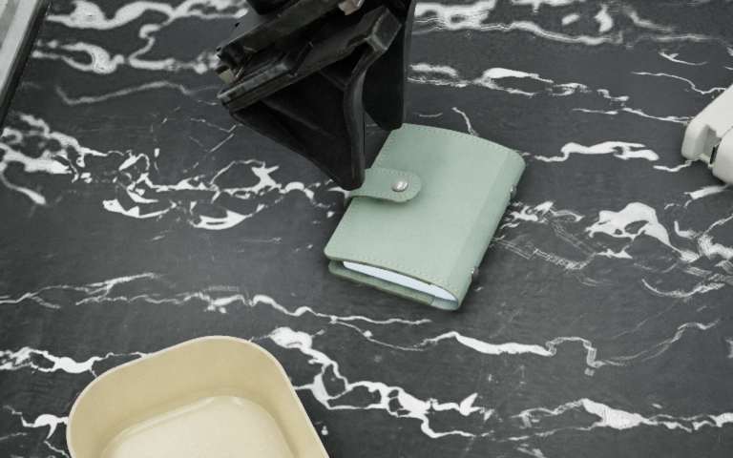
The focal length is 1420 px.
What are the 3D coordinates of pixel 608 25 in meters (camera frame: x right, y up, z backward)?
(0.148, 0.124, -0.869)

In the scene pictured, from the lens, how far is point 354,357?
27.87 inches

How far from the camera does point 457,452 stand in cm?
67.1

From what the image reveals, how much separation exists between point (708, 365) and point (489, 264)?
0.123 m

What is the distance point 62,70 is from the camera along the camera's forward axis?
2.782 ft

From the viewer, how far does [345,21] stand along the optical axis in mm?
701

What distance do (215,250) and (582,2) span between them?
29.3cm

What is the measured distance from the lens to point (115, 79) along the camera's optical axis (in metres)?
0.842

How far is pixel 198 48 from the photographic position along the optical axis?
33.84 inches

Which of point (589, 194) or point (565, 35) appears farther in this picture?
point (565, 35)

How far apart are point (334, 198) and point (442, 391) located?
0.139 meters

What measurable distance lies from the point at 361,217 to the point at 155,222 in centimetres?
11.3

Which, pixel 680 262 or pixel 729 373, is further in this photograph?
pixel 680 262

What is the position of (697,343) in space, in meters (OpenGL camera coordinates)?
(0.165, -0.057, -0.711)

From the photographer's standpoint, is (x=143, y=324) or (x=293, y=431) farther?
(x=143, y=324)

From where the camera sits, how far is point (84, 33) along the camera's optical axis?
2.852ft

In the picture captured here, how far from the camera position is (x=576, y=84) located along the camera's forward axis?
0.835 meters
